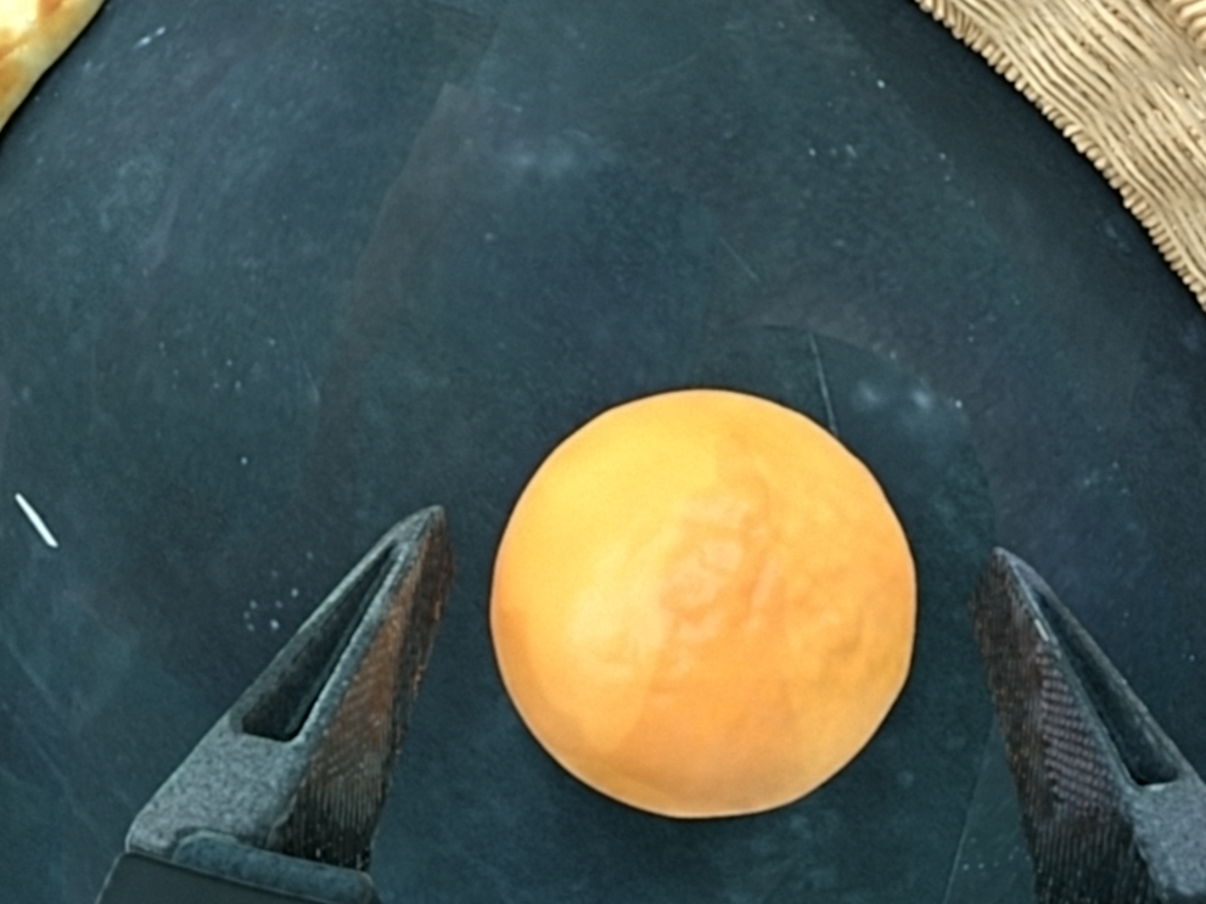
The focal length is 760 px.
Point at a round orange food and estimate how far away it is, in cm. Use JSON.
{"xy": [700, 645], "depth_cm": 9.1}
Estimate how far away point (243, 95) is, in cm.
15.4
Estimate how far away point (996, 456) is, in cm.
16.0
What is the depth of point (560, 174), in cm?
15.6
